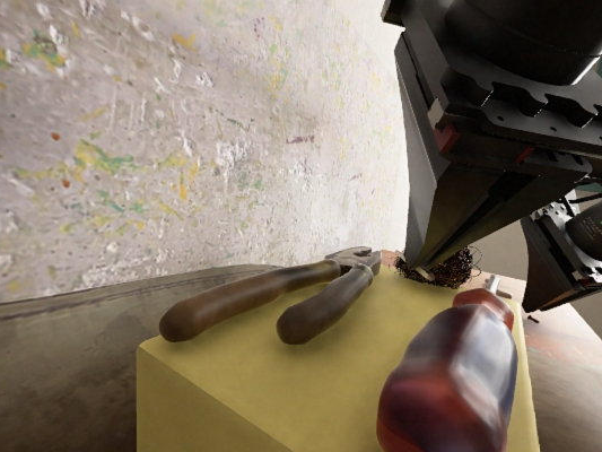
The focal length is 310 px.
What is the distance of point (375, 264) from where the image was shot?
0.22 meters

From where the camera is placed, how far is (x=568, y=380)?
25.6 centimetres

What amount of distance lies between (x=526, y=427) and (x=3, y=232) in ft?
0.87

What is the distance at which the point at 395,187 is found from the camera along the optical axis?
88.1cm

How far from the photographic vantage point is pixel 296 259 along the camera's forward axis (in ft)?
1.55

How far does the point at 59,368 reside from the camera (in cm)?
20.1

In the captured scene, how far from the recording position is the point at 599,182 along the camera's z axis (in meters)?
0.29

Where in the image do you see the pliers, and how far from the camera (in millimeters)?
(331, 305), 131 millimeters

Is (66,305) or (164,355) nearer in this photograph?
(164,355)

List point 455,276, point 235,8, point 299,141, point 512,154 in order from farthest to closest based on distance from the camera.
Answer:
point 299,141 > point 235,8 > point 455,276 > point 512,154

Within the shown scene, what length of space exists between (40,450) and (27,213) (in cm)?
12.8

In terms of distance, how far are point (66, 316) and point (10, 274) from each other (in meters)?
0.04

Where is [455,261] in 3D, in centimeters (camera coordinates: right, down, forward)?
(10.1, 2.3, 19.6)

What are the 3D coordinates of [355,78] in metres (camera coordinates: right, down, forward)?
(0.097, -0.259, 0.540)

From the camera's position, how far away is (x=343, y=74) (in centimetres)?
50.2

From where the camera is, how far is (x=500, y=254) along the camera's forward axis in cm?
194.2

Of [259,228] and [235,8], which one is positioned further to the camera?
[259,228]

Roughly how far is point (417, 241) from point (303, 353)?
0.268 ft
